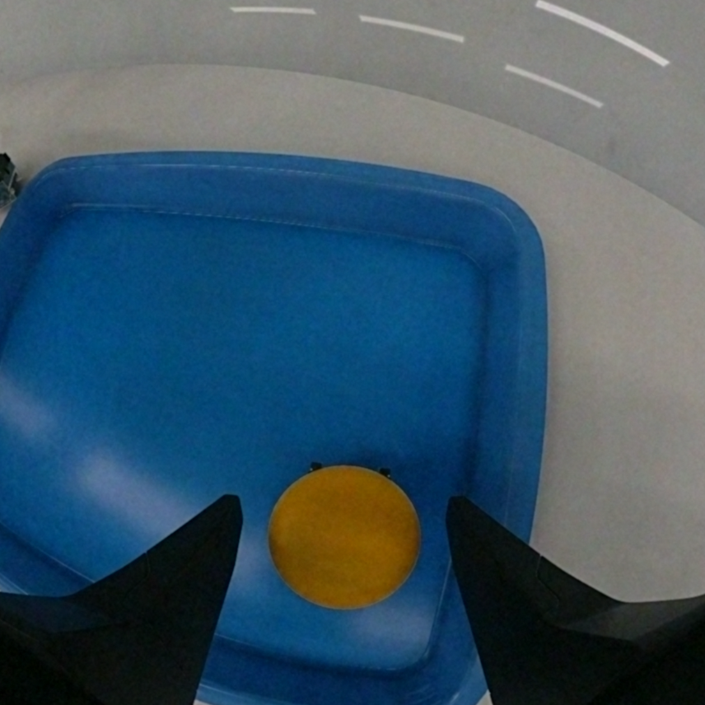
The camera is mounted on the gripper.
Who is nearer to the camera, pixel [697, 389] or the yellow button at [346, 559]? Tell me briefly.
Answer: Closer: the yellow button at [346, 559]
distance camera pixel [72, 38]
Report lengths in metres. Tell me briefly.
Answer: Around 0.26 m.
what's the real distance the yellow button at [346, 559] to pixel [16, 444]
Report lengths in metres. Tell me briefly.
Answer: The distance is about 0.22 m.
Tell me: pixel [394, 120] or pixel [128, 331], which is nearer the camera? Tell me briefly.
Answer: Pixel [128, 331], I think.
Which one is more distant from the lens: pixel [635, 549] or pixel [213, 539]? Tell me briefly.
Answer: Pixel [635, 549] is the farther one.
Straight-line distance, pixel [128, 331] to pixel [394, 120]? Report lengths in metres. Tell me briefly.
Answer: Estimated: 0.23 m.
